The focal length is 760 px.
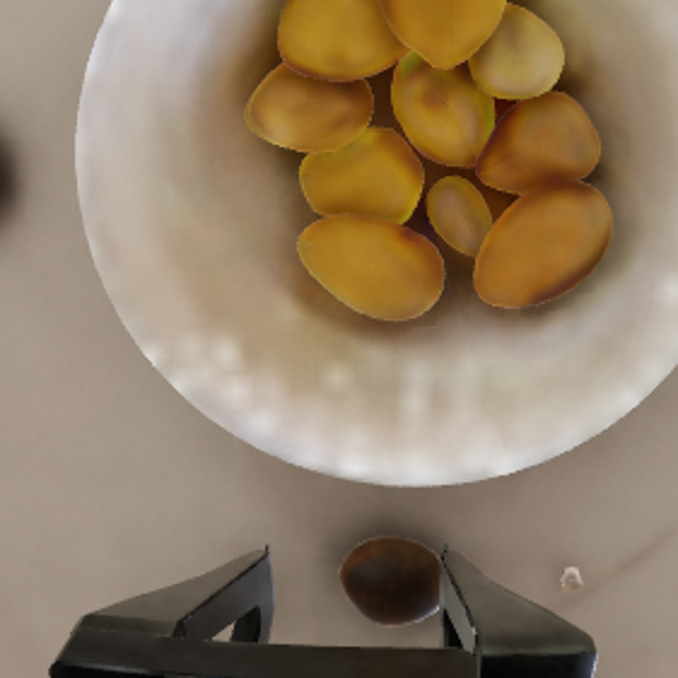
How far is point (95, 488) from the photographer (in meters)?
0.208

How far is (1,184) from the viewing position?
7.41 inches

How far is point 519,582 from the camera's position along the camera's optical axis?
0.676 ft

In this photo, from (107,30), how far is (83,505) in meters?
0.143

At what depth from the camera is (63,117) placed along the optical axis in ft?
0.600

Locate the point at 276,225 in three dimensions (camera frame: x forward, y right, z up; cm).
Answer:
(16.8, -1.4, 2.5)

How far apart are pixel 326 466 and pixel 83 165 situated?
65 mm

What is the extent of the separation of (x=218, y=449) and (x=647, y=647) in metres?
0.146

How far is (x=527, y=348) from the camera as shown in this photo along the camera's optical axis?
0.157 m

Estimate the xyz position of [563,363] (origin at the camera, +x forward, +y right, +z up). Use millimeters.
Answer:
(148, 45, -5)

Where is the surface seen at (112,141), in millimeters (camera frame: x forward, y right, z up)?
(126, -40, 35)

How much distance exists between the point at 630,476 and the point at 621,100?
0.342 feet

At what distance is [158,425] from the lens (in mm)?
202

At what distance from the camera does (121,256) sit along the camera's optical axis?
12.7 centimetres

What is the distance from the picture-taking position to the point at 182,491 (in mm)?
206

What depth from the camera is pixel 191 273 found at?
152 mm
